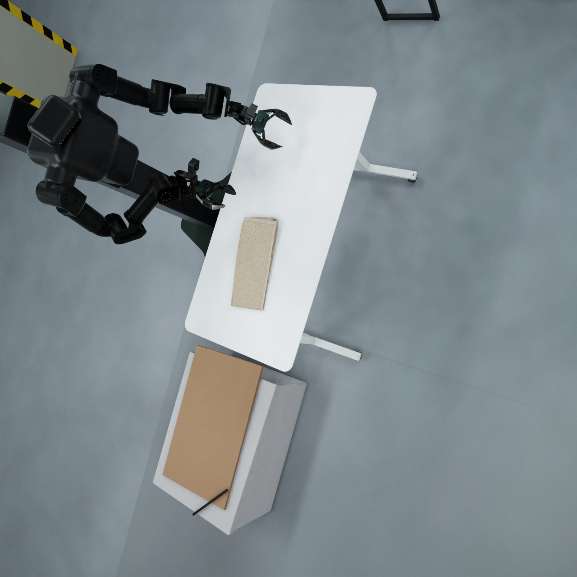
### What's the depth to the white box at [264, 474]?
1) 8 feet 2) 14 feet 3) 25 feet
1)

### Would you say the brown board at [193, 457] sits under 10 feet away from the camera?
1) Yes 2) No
1)

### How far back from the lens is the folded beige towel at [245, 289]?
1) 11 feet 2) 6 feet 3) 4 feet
2)

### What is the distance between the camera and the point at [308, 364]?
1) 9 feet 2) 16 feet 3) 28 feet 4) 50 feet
1)

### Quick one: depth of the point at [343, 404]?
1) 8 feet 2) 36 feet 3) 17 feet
1)

